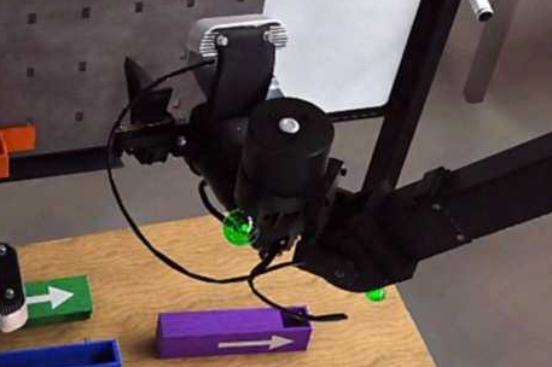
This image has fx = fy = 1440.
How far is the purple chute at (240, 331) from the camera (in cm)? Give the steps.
Actual size ≈ 14.3 cm
Edges: (155, 336), (312, 328)
Size in the image = sqrt((312 - 155)^2 + (336 - 328)^2) = 157 px
Distance = focal length * actual size / size in the image = 1440 * 14.3 / 157 = 131.2 cm
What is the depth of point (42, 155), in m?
1.50
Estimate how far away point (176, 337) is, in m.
1.29
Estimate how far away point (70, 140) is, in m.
1.44
